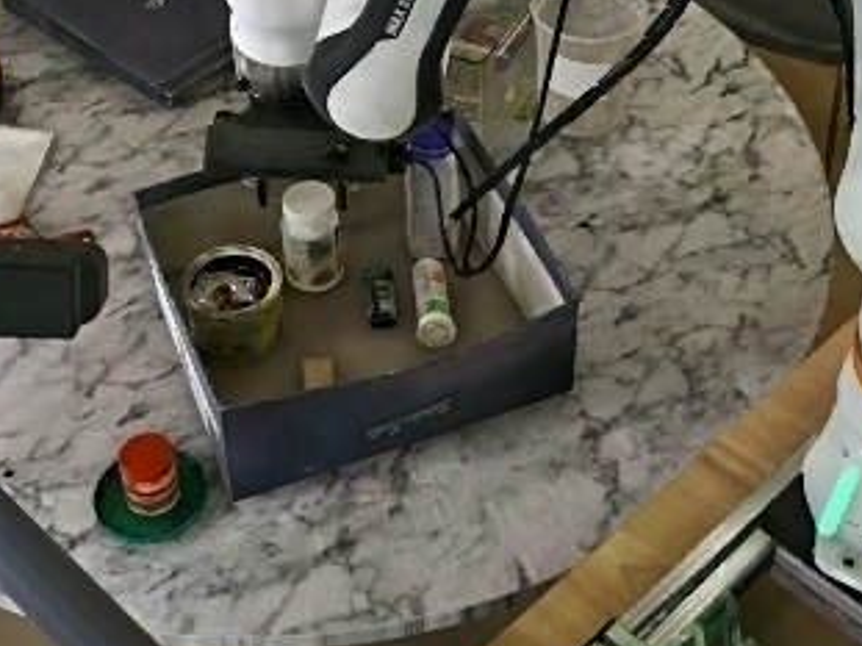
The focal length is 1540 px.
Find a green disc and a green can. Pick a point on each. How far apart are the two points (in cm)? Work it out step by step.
Green disc: at (131, 530), depth ~ 122.0 cm
Green can: at (259, 320), depth ~ 133.3 cm
Difference in the image plane ~ 17.6 cm
Depth difference = 133.3 - 122.0 = 11.3 cm
Distance = sqrt(difference in the image plane**2 + depth difference**2) = sqrt(17.6**2 + 11.3**2) = 20.9 cm
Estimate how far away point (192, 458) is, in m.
1.27
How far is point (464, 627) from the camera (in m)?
2.01
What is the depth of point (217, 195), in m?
1.40
